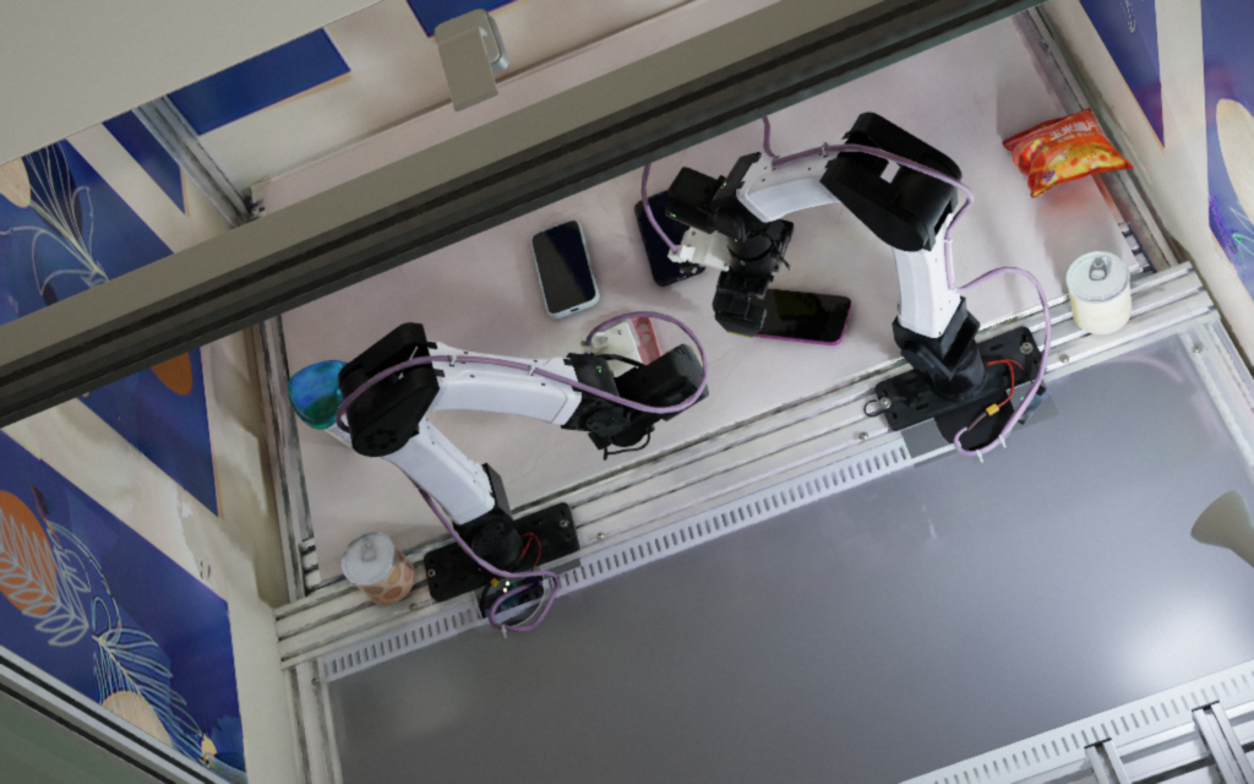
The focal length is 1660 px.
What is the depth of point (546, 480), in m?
2.147
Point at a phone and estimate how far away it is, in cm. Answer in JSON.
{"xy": [559, 249], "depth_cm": 232.0}
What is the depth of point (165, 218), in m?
2.330
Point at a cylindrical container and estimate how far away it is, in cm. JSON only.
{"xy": [376, 578], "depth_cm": 206.7}
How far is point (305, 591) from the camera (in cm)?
218.8
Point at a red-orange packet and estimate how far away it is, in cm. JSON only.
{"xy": [1055, 146], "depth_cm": 209.0}
